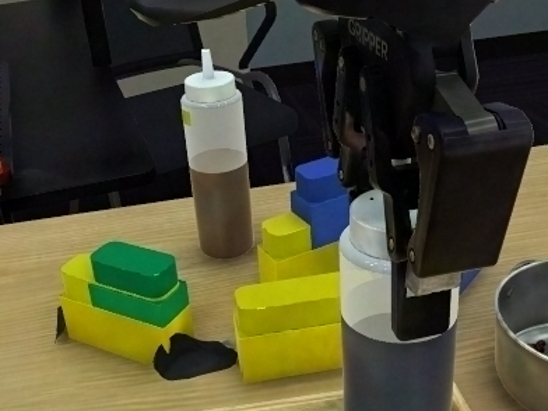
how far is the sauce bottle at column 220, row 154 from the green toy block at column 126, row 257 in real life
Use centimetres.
12.9 cm
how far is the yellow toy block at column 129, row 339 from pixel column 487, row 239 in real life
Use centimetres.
33.5 cm
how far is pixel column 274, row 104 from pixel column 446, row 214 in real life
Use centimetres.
159.5 cm
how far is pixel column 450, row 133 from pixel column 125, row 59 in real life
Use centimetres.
193.4 cm
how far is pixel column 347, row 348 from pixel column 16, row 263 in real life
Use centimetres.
42.4 cm
